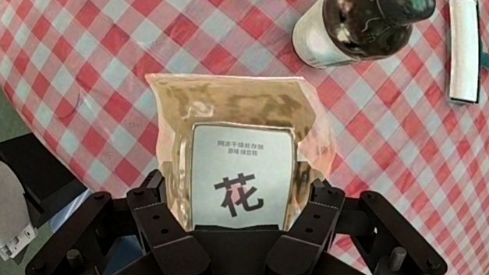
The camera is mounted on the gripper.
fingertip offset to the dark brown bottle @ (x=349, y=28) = Right: 7.0 cm, then up: 9.2 cm, then forward: 0.7 cm
